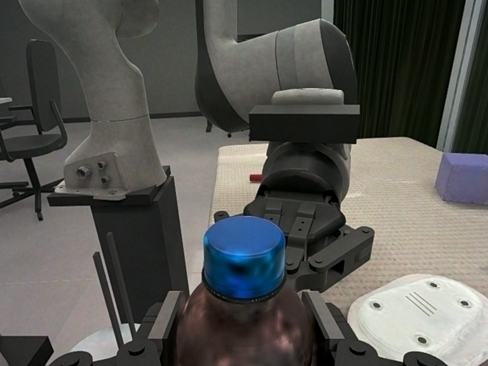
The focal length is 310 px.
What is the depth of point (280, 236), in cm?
10.8
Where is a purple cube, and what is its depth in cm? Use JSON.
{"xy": [475, 176], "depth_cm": 52.3}
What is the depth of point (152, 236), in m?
0.654
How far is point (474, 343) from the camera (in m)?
0.271
